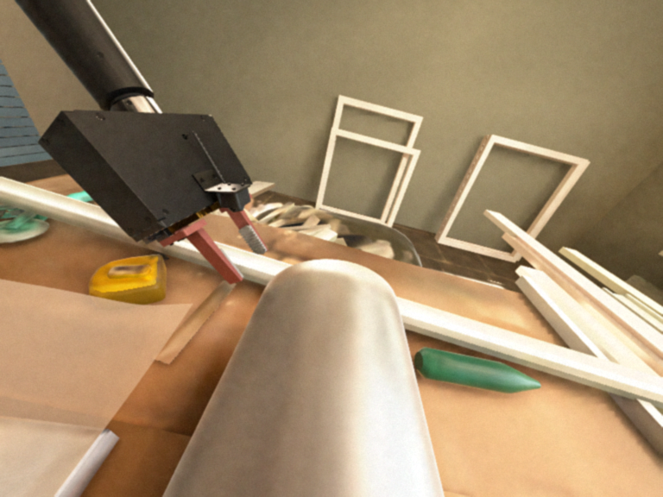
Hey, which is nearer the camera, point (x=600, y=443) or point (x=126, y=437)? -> Point (x=126, y=437).
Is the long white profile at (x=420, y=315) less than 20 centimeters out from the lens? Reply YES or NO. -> NO.
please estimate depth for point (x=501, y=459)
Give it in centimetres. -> 17.9 centimeters.
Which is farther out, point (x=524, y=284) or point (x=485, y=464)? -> Point (x=524, y=284).
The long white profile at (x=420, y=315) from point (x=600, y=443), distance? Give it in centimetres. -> 20.4 centimeters.
